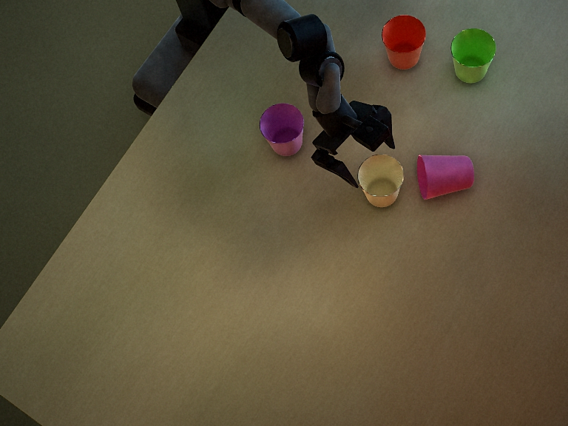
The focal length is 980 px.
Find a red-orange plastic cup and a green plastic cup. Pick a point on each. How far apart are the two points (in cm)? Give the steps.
Red-orange plastic cup: at (400, 46), depth ≈ 181.7 cm
Green plastic cup: at (478, 46), depth ≈ 175.8 cm
Gap across the image ≈ 13.2 cm
Depth gap = 181.7 - 175.8 = 5.9 cm
Straight-line distance = √(gap across the image² + depth gap²) = √(13.2² + 5.9²) = 14.5 cm
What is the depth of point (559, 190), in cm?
169.1
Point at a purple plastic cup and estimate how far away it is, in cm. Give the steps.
Pixel: (289, 137)
Opposite edges: (281, 103), (281, 155)
Span in the image = 155 - 103 = 52 px
True span ≈ 9.5 cm
Depth = focal length · true span / span in the image = 980 · 9.5 / 52 = 179.0 cm
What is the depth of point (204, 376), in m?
1.655
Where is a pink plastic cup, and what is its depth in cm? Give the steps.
Pixel: (455, 177)
Opposite edges: (445, 155), (445, 194)
Span in the image = 194 - 155 = 39 px
True span ≈ 6.7 cm
Depth = focal length · true span / span in the image = 980 · 6.7 / 39 = 168.4 cm
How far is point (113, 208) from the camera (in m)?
1.779
